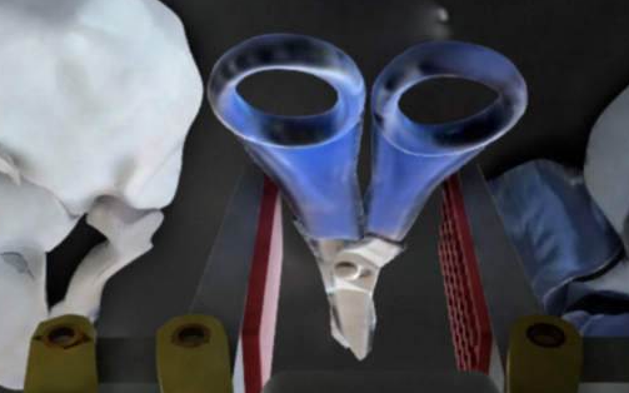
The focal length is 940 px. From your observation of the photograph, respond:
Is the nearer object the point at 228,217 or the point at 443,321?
the point at 228,217

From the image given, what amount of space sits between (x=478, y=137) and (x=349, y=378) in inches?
3.67

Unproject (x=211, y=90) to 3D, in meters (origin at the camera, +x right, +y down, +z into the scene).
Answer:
(-0.018, -0.018, 0.165)

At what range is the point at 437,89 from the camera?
0.967 ft

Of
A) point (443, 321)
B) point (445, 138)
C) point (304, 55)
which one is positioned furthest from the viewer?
point (443, 321)

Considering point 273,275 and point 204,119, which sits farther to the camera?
point 204,119

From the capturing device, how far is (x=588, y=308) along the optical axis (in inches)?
12.88

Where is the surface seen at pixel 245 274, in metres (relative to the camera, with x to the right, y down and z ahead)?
(-0.012, 0.014, 0.167)

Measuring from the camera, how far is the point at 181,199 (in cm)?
34.5

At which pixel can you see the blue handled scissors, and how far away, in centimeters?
(357, 254), 21.8 centimeters

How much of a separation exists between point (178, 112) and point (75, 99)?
0.03 meters

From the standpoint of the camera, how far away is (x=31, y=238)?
33.3cm

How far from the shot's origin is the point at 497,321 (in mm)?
154

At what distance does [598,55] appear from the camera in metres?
0.28

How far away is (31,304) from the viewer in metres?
0.38

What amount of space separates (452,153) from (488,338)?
41 millimetres

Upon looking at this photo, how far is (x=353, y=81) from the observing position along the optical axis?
162 millimetres

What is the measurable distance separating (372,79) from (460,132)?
0.12 m
